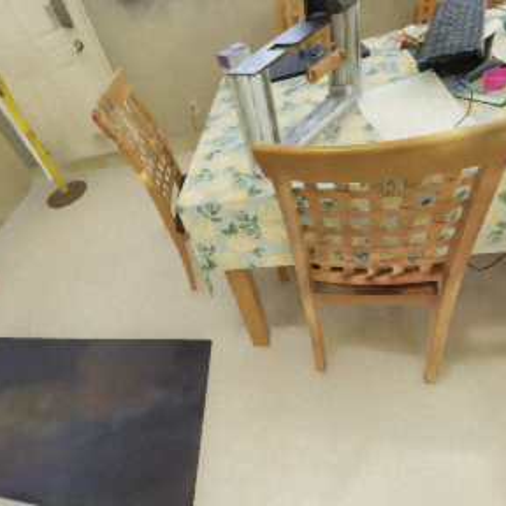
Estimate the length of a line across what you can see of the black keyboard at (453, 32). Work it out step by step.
True size ≈ 14.8 cm
Endpoints: (427, 32), (484, 32)
Apparent size = 484 - 427 = 57 px
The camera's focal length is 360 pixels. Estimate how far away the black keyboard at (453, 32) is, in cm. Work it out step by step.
Distance = focal length · true size / apparent size = 360 · 14.8 / 57 = 93.5 cm
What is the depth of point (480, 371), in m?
1.159
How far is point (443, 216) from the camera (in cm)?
72.1
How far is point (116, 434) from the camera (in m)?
1.355
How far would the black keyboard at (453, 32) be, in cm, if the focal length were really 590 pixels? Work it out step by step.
Distance = focal length · true size / apparent size = 590 · 14.8 / 57 = 153.2 cm
